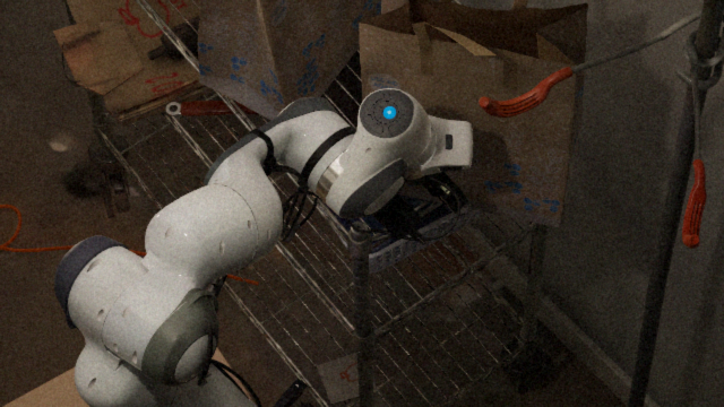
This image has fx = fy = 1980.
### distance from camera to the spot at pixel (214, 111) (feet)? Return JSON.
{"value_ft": 11.0}

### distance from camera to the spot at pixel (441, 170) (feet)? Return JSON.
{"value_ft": 8.8}

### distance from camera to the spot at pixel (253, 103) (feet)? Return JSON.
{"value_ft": 10.0}

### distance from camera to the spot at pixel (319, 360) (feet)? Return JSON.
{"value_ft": 12.9}

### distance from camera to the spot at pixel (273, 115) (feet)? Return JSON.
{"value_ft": 9.9}

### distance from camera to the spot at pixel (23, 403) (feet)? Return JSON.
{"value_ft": 10.1}

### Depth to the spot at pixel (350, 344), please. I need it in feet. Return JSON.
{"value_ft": 13.0}

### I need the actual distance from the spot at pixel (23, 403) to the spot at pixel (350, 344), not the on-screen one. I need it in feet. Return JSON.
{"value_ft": 3.3}

